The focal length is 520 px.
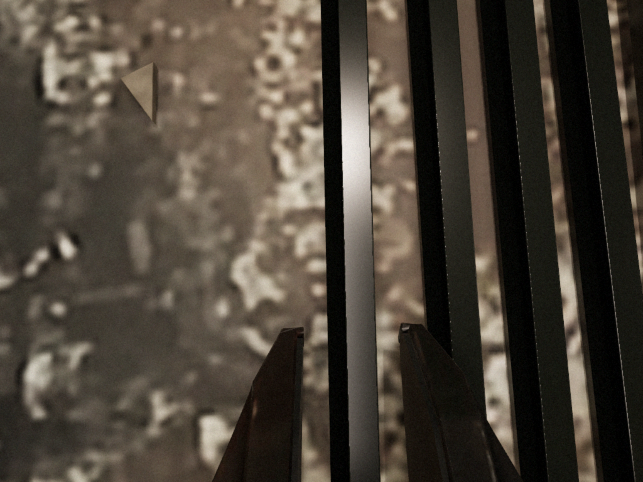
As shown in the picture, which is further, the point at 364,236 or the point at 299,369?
the point at 364,236

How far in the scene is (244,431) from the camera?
9.0 cm

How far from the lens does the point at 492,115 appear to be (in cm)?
14.6

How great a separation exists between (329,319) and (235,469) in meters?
0.059

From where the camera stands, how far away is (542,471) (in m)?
0.134

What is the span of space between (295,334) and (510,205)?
7.3 centimetres

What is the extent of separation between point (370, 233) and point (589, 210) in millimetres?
62

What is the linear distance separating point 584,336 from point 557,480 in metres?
0.038

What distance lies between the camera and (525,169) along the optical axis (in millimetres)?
138

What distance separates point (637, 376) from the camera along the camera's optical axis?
5.26 inches

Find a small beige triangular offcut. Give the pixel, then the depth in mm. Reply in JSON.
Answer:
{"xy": [139, 89], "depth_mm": 147}

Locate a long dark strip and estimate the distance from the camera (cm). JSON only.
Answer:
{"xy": [340, 63], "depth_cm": 14.1}

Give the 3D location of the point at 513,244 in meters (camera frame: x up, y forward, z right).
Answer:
(-0.001, 0.143, 0.053)

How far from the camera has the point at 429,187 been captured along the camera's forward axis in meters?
0.144

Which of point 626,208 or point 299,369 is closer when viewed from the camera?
point 299,369

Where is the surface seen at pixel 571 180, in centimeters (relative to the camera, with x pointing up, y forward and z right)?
(1.7, 14.4, 6.9)

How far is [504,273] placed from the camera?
0.466ft

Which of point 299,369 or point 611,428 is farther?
point 611,428

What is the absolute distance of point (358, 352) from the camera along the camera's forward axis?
13.4cm
